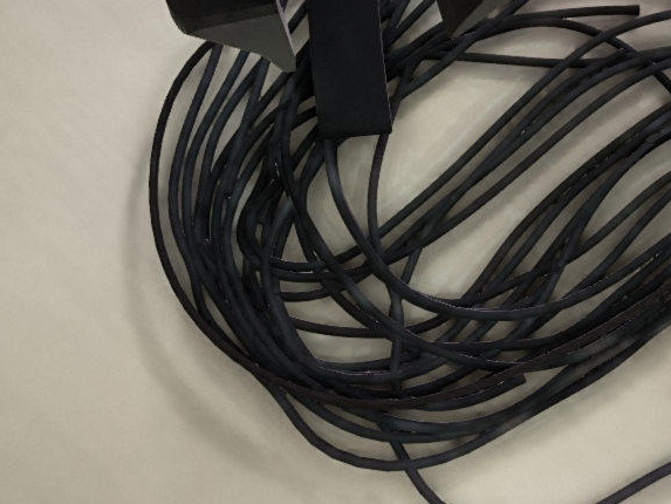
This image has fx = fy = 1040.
Distance of the black cords seen at column 631, row 313 from the lens?
Answer:
About 31.5 cm.
distance from camera to the point at column 81, row 308?
Answer:
About 33.6 cm.
Please tell me the depth of the point at column 303, row 199 as seen from the camera.
Answer:
About 33.8 cm.
Checking: how far is the point at column 280, row 374 from my camera right now?
Answer:
About 32.2 cm.
Looking at this photo, what's the depth of the point at column 392, row 43?
Answer:
About 35.8 cm.
quick q: the point at column 250, row 468 under 70 cm from the cam? Reply YES or NO.
Answer:
YES.
Compute the depth of the point at column 82, row 332 in camera coordinates.
Answer:
About 33.3 cm.
The point at column 190, row 292 is how far from the camera?
Answer:
About 33.6 cm.
